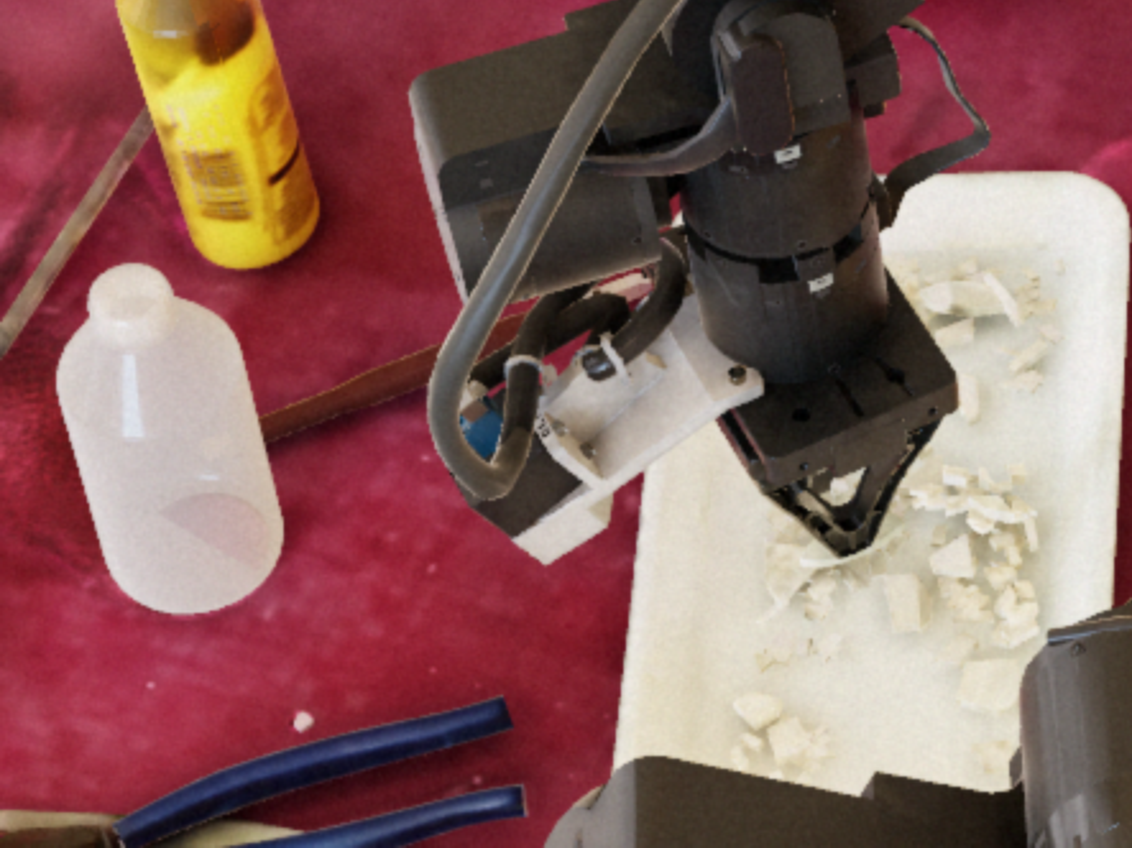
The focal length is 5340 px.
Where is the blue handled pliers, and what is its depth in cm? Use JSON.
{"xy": [213, 793], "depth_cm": 165.8}
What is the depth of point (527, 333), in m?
1.588
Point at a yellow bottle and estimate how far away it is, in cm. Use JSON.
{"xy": [264, 164], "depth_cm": 178.3}
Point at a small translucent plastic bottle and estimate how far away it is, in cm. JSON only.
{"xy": [192, 402], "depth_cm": 165.4}
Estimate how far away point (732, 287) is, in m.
1.568
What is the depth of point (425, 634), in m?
1.709
